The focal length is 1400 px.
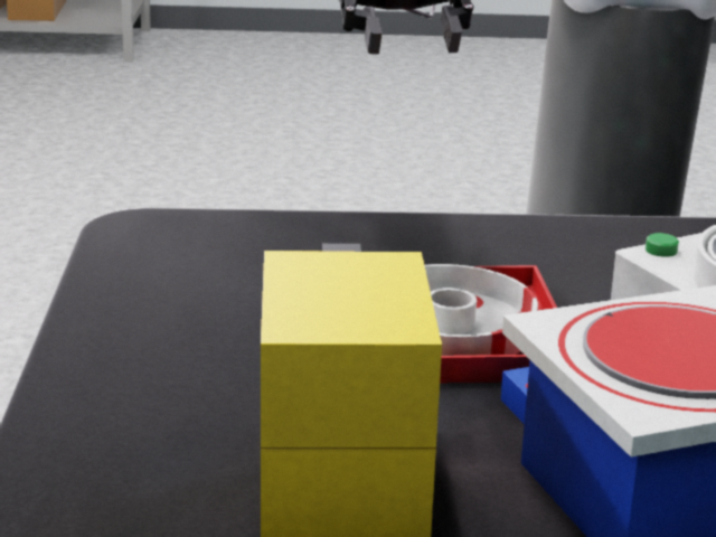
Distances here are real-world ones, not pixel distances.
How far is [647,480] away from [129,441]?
1.079 feet

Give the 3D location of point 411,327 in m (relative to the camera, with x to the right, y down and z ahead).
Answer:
(0.029, 0.032, 0.762)

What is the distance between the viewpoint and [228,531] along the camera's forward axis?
79.6cm

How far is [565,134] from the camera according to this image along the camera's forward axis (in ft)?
4.83

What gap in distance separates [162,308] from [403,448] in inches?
13.77

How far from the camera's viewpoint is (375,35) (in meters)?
0.95

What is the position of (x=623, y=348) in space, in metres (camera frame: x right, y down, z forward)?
(0.150, 0.045, 0.794)

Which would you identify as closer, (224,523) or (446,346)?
(224,523)

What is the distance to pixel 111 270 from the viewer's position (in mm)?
1128

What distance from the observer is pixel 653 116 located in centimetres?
143.7

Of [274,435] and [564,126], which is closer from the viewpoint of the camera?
[274,435]

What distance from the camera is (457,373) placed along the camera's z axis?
3.161 feet

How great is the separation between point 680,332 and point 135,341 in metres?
0.40

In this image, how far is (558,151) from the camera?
148.7 cm

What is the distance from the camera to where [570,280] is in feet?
3.72

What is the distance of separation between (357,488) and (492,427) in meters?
0.16

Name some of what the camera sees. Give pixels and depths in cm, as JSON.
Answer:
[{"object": "yellow box", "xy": [363, 444], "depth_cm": 76.6}, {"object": "wafer", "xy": [632, 344], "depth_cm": 80.0}]

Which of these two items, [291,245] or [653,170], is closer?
[291,245]
